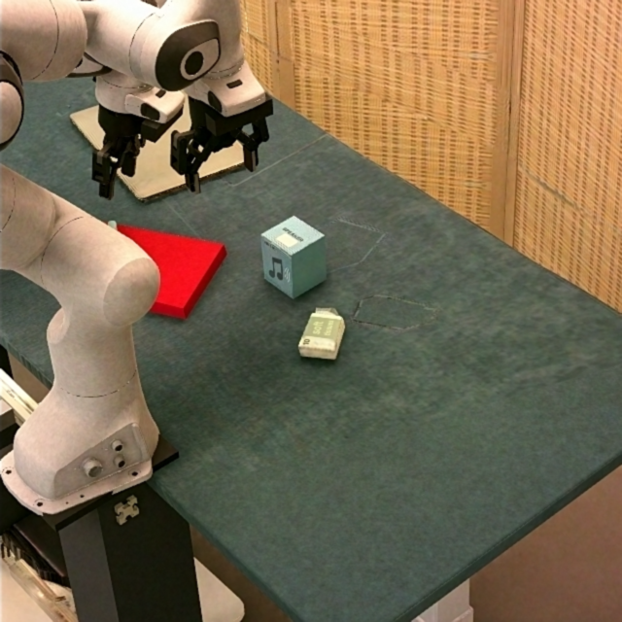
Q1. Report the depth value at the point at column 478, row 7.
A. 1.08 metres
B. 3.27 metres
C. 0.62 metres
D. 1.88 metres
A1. B

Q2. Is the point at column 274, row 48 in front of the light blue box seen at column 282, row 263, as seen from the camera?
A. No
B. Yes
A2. A

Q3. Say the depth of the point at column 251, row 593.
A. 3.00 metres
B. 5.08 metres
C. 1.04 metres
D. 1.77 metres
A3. A

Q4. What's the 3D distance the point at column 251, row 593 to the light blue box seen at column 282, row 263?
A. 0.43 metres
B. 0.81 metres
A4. B

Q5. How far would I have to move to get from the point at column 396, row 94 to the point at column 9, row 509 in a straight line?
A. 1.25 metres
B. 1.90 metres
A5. A

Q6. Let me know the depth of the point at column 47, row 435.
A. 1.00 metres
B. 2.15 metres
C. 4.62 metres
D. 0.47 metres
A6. B

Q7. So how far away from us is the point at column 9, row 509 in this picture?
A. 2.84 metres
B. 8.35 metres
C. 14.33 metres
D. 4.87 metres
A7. A

